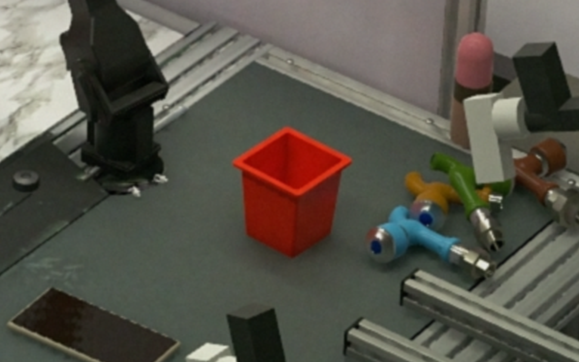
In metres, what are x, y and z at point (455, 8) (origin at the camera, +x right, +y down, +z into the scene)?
(0.181, -0.188, 4.047)

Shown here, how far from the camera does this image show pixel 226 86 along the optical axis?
4.14 metres

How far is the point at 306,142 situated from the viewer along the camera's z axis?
389.1 centimetres

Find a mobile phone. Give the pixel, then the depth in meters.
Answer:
(64, 334), 3.735 meters

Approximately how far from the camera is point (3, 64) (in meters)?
4.15

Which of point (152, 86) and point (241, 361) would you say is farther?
point (152, 86)

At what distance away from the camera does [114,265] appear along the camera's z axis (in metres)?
3.85

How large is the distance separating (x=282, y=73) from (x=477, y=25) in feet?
0.80

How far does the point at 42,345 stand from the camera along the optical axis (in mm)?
3736

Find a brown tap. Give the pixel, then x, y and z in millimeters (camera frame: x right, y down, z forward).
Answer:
(566,210), at (293, 31, 3927)

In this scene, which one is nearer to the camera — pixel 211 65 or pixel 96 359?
pixel 96 359

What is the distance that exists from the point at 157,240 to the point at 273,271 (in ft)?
0.43

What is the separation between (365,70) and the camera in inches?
163.38

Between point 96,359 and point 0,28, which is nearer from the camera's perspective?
point 96,359

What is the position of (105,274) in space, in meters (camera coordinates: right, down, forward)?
(-0.190, 0.096, 3.839)

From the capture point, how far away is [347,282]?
3.85m

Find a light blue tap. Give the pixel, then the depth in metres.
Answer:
[396,237], 3.855 metres

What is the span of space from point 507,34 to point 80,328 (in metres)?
0.77

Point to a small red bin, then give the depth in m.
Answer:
[293,200], 3.826 m

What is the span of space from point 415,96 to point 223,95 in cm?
21.3

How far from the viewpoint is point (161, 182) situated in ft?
13.04
